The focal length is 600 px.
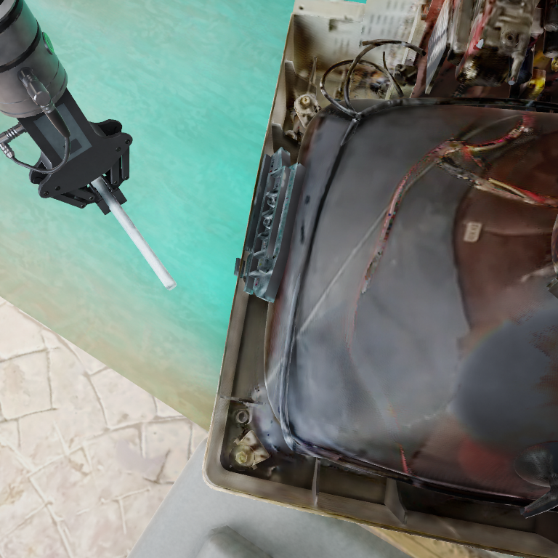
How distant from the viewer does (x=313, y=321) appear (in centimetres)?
45.1

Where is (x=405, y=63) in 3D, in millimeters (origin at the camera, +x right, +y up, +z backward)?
(117, 200, -555)

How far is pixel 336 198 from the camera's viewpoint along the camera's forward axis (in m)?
0.461

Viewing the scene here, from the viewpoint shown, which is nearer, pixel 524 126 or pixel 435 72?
pixel 524 126

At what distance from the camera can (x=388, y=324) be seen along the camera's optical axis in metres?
0.412

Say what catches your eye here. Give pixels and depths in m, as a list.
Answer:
- dark bracket (269, 268): 0.482 m

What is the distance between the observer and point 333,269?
17.50 inches

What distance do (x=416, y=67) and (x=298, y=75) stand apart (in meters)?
0.108

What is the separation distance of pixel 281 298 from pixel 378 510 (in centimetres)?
19.3

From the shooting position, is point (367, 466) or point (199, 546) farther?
point (199, 546)

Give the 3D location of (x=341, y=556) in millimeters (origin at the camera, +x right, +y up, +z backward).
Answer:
(99, -443, -955)

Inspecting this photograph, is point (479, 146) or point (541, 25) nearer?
point (479, 146)

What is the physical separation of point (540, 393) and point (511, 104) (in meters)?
0.248

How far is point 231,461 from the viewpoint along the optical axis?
0.501 metres

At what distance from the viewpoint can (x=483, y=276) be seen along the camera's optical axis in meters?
0.376

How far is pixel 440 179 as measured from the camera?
413 mm

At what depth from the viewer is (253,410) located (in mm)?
551

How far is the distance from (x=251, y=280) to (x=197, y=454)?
24.21 inches
